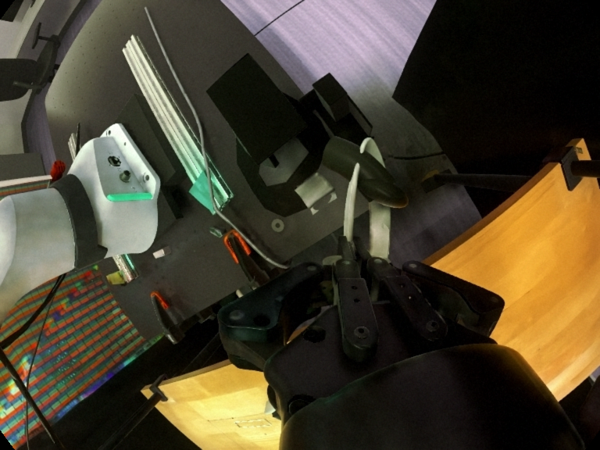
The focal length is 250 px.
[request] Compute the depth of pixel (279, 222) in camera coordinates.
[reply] 34.5 cm.
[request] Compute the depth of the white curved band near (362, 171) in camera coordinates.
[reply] 16.3 cm.
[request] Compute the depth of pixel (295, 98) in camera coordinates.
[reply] 30.8 cm.
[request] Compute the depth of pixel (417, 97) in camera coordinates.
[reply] 79.4 cm.
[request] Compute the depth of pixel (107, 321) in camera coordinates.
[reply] 77.6 cm.
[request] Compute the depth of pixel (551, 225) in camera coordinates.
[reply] 23.6 cm.
